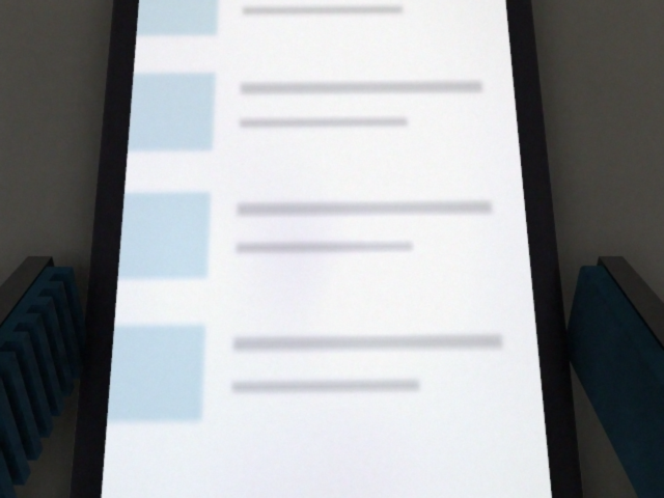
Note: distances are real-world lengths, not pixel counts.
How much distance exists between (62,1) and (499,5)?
8.7 cm

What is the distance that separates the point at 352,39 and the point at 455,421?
0.217 feet

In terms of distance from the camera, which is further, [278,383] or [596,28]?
[596,28]

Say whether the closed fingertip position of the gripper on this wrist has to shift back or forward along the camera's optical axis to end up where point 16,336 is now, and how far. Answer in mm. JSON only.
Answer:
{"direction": "back", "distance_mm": 20}

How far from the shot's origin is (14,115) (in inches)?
5.01

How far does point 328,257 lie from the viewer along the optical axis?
0.341ft

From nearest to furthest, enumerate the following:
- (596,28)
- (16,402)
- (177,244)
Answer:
(16,402), (177,244), (596,28)

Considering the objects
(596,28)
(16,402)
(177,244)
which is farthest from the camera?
(596,28)

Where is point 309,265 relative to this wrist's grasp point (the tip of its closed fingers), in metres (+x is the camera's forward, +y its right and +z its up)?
(0.003, -0.003, 0.006)

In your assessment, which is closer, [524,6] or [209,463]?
[209,463]

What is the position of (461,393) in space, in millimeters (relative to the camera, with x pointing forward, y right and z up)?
(98, 19, -22)

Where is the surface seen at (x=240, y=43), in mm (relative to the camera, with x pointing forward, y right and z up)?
(114, -16, 36)

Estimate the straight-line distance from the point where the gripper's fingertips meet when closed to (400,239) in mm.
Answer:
16

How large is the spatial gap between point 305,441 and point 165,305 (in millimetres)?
30

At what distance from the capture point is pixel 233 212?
106mm

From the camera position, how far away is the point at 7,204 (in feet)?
0.402

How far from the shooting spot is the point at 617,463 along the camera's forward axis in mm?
111

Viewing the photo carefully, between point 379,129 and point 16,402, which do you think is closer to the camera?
point 16,402

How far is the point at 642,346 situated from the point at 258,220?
0.058 meters

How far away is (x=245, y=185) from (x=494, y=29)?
52mm

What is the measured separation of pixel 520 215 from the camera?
106mm

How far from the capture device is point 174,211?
0.347ft

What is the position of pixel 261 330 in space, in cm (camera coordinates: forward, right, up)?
(10.1, -1.1, -1.3)

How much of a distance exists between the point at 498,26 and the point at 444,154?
0.087 ft

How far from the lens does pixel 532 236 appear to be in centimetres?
10.5

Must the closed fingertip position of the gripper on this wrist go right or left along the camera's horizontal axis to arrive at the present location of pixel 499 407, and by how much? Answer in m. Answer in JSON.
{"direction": "right", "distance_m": 0.026}

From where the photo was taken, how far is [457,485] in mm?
95
